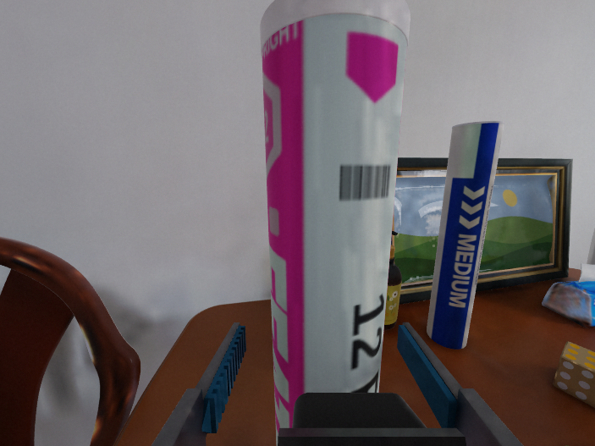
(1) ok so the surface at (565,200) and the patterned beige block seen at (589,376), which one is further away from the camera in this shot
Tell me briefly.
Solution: The surface at (565,200) is the more distant one.
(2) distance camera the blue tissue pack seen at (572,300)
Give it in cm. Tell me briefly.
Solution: Maybe 47.8 cm.
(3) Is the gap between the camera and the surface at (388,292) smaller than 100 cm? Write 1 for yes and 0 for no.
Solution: 1
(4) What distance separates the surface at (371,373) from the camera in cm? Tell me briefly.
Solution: About 12.2 cm.
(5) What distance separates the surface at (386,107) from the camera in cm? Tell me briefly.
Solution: Roughly 8.8 cm.
